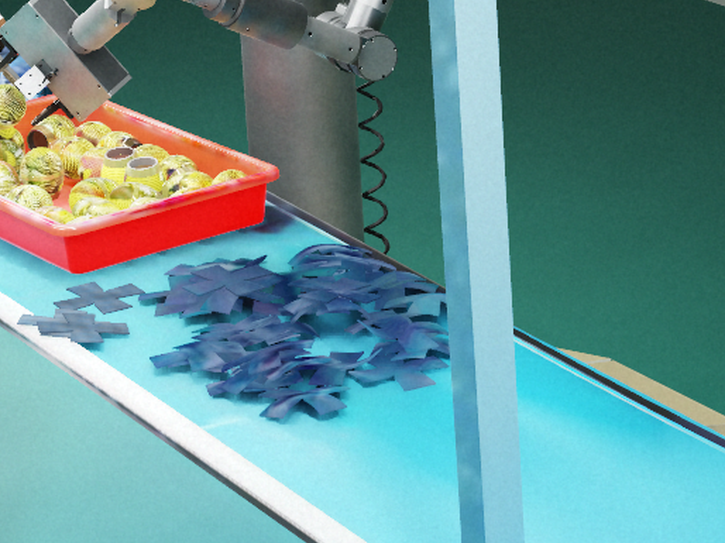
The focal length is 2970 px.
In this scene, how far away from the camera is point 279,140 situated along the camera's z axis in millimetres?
4106

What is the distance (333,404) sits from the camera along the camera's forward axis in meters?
3.043

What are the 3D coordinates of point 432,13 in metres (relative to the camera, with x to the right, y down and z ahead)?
(0.055, -0.203, 2.339)

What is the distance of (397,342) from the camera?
320.2 centimetres

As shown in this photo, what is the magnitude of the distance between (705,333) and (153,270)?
1902mm

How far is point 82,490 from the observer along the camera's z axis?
2.905m

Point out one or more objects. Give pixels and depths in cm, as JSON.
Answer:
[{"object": "thin purple-blue scrap", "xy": [411, 382], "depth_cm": 310.6}, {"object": "speckled yellow-green ornament", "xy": [4, 109], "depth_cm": 367.0}]

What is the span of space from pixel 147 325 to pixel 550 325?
2025 mm

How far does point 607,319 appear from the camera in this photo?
5.266 metres

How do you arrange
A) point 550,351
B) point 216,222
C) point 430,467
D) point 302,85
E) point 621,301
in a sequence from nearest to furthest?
point 430,467 < point 550,351 < point 216,222 < point 302,85 < point 621,301

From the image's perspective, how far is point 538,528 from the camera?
2770mm

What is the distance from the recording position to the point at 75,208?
11.669ft

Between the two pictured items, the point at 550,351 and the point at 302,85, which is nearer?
the point at 550,351

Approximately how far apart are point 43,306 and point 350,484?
633 mm

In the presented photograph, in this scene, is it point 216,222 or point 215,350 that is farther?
point 216,222

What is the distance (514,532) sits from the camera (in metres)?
2.480

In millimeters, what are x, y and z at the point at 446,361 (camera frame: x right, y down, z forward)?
(89, 96, 3165)

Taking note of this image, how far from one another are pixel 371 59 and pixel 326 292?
48.5 cm
